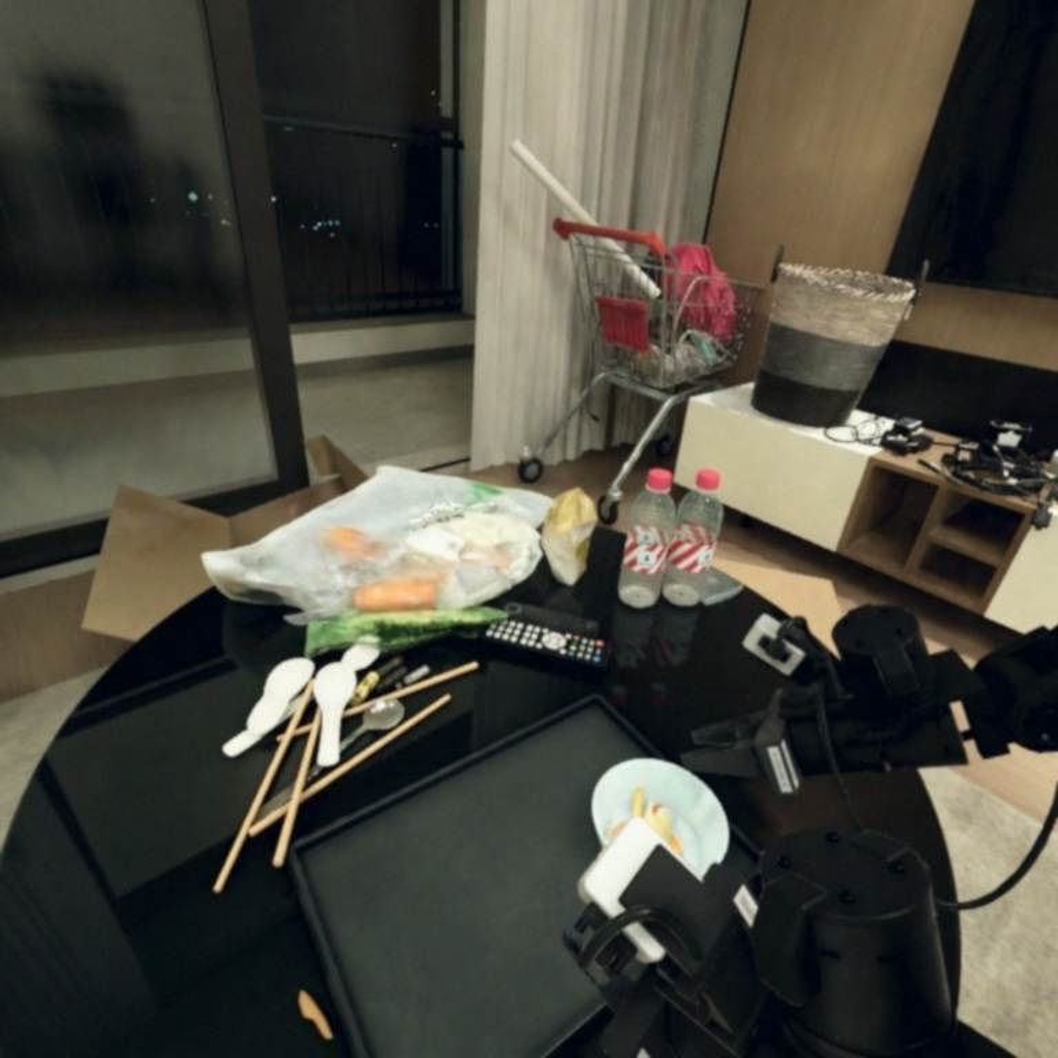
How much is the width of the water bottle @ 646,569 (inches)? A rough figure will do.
Roughly 2 inches.
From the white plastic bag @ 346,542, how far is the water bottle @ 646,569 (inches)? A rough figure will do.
Roughly 16 inches.
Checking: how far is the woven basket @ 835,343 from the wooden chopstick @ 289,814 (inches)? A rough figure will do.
Roughly 65 inches.
